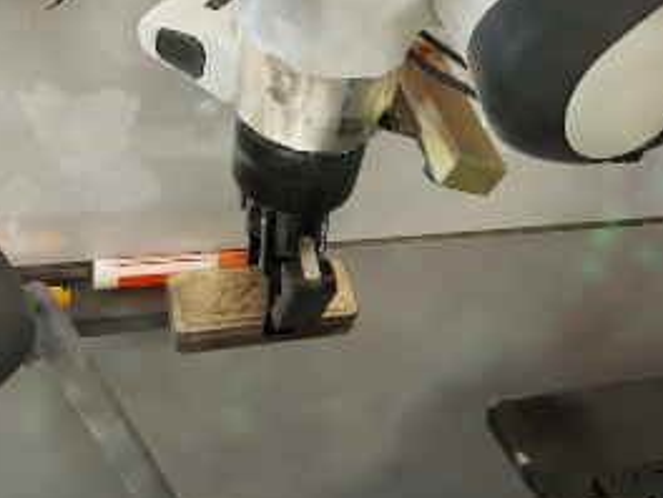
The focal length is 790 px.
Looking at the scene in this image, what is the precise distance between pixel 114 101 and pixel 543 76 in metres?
0.385

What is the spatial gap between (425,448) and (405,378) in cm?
12.9

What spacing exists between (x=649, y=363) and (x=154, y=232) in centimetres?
65.7

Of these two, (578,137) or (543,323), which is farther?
(543,323)

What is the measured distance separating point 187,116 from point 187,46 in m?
0.215

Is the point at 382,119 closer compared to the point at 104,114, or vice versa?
the point at 382,119

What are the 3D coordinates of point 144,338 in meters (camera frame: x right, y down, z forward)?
(-0.163, 0.079, 0.716)

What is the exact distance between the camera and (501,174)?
0.431 m

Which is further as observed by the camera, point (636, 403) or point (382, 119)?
point (636, 403)

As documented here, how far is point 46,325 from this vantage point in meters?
0.544

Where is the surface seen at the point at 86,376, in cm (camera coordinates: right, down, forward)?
(-16.7, 8.8, 56.5)

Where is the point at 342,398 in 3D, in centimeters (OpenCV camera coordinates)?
(1.3, 15.9, 83.5)

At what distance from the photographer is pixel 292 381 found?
0.799 metres

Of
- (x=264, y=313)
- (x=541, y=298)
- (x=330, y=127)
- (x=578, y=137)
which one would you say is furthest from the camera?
(x=541, y=298)

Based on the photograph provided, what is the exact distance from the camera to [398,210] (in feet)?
2.379

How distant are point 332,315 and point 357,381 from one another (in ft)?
0.951

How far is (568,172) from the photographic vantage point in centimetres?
76.3

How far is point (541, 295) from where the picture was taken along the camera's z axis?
845 millimetres

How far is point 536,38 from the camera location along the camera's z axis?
0.292 metres

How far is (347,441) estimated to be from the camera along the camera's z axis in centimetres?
87.5

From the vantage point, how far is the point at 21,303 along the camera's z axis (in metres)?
0.507

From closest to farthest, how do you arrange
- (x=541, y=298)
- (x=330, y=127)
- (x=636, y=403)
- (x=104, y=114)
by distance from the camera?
(x=330, y=127) < (x=104, y=114) < (x=636, y=403) < (x=541, y=298)

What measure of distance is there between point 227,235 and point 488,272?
0.911 ft
